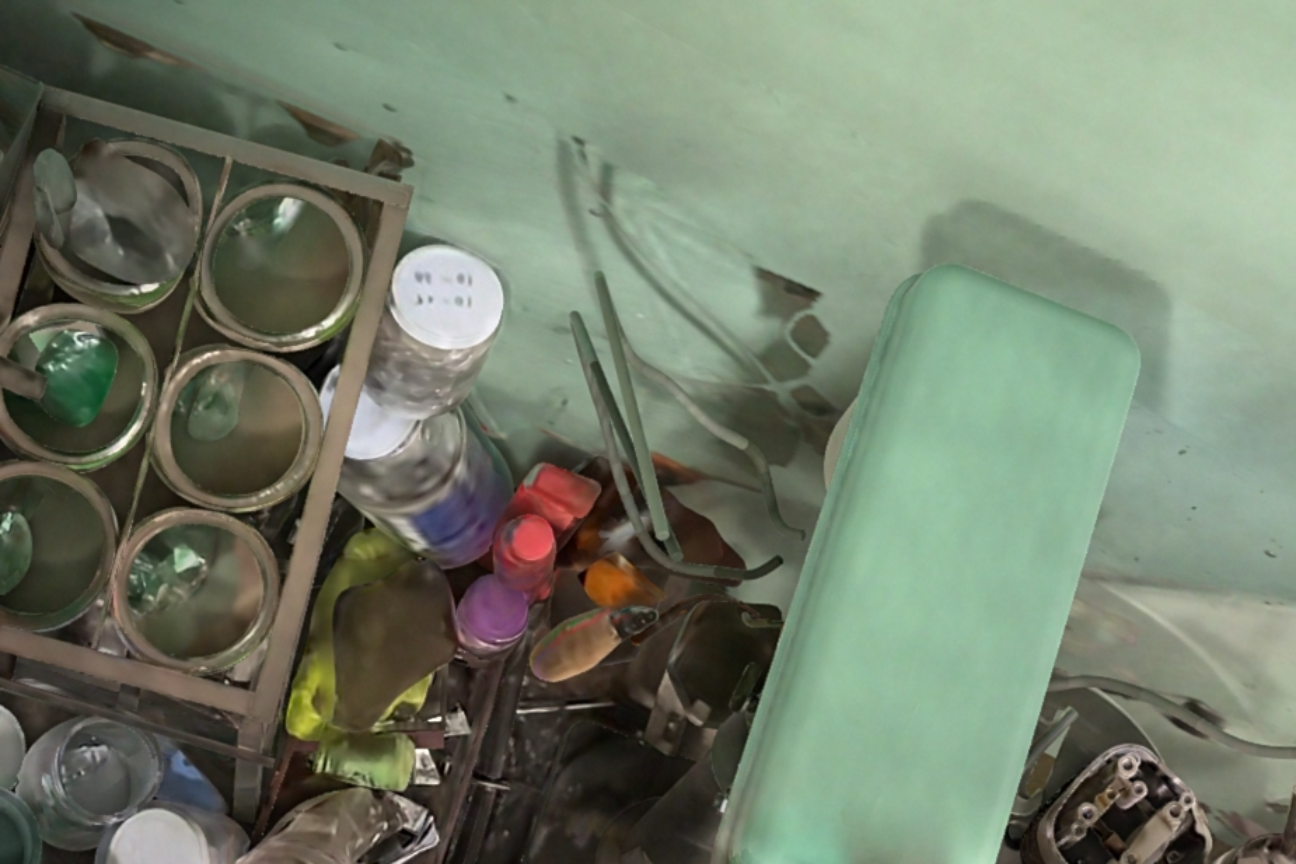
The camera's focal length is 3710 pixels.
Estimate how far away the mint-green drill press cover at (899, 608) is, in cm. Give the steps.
Actual size ~ 17.5 cm
Edge pixels: (800, 576), (1054, 658)
Size in the image = sqrt((1054 - 800)**2 + (658 - 576)**2) = 267 px
Distance from the camera = focal length * actual size / size in the image = 3710 * 17.5 / 267 = 243.2 cm
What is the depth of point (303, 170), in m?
2.79
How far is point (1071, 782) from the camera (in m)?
2.81
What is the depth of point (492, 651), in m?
3.22
